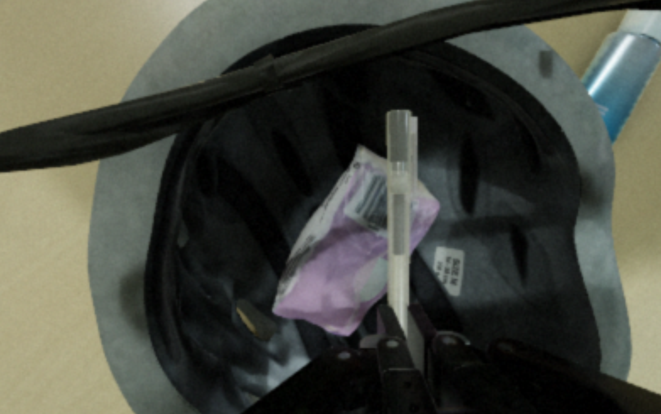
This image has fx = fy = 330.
distance to point 202,367 minus distance to point 163,207 (millimetres) = 31
distance to point 491,293 minus distance to point 516,59 (millimetres) = 93
distance to the purple packet at 340,237 minus distance to point 225,43 (millimetres) = 74
distance to point 0,293 minus distance to point 426,225 (millimetres) = 57
point 163,207 to the purple packet at 340,237 straight line (millimetres) = 91
